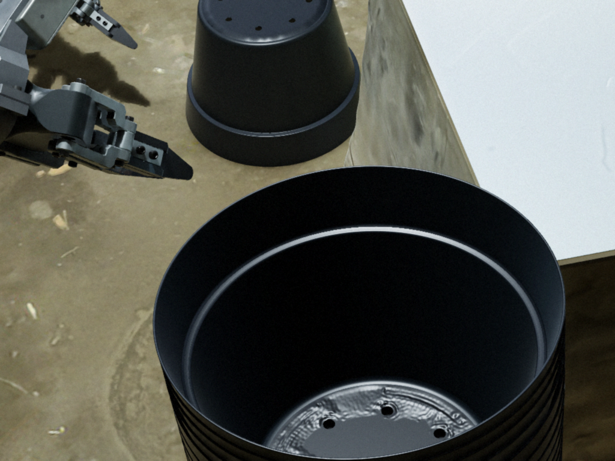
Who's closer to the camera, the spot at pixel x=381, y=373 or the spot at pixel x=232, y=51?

spot at pixel x=381, y=373

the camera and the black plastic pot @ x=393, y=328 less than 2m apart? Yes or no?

yes

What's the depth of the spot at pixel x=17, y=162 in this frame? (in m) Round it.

1.56

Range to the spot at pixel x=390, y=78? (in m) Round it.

1.19

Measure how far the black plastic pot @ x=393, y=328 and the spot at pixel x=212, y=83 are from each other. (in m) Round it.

0.71

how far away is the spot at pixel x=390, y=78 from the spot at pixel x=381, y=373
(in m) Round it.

0.40

